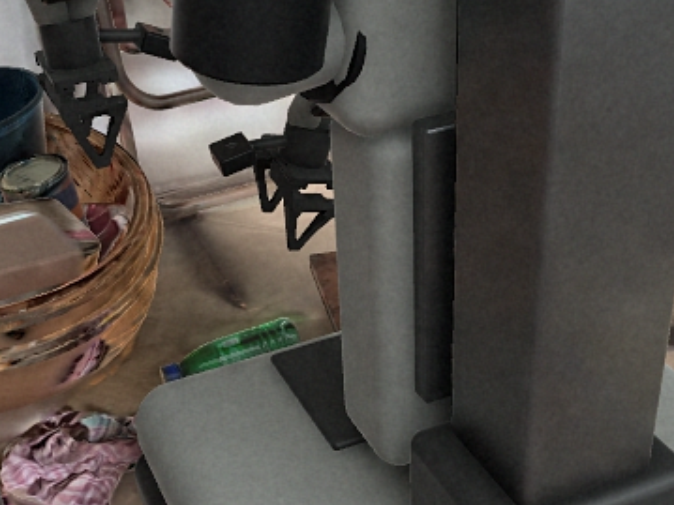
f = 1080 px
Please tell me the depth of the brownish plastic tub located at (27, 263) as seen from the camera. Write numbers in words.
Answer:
forty-seven inches
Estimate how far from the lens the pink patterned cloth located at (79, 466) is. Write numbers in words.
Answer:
forty-six inches
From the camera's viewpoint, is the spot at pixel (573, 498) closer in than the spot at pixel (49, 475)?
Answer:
yes
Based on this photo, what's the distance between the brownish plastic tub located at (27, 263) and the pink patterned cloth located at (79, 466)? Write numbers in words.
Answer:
nine inches
